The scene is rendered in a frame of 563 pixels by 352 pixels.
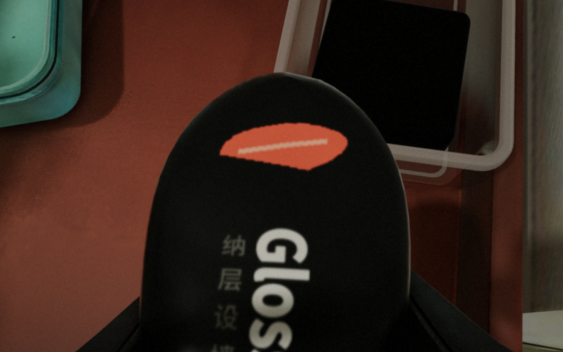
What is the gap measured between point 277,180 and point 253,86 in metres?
0.022

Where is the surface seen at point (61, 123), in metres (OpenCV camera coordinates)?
(-0.151, -0.036, 0.301)

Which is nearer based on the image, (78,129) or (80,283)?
(80,283)

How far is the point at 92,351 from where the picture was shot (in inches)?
2.66

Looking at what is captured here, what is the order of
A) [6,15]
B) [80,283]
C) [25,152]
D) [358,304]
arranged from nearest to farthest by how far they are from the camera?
1. [358,304]
2. [80,283]
3. [25,152]
4. [6,15]

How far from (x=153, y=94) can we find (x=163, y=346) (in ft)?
0.846

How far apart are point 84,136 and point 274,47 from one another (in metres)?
0.145

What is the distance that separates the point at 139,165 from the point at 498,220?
21.6cm

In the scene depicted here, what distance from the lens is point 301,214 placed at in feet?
0.253

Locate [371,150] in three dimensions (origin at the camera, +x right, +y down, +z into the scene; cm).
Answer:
(1.8, -0.5, 8.4)

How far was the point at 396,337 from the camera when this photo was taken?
0.072 meters

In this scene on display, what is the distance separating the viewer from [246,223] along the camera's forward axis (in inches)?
3.02

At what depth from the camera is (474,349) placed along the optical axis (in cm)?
6.2

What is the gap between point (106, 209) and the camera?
0.277 m

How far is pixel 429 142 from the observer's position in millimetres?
250

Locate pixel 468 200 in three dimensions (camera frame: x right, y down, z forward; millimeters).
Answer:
(109, 14, 247)

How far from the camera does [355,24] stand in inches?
10.80

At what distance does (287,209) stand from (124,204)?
8.84 inches

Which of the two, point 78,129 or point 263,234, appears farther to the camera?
point 78,129

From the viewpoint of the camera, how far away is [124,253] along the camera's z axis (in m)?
0.266

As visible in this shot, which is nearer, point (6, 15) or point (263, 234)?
point (263, 234)

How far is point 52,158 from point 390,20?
0.240 meters

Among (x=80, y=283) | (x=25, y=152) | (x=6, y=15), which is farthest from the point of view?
(x=6, y=15)
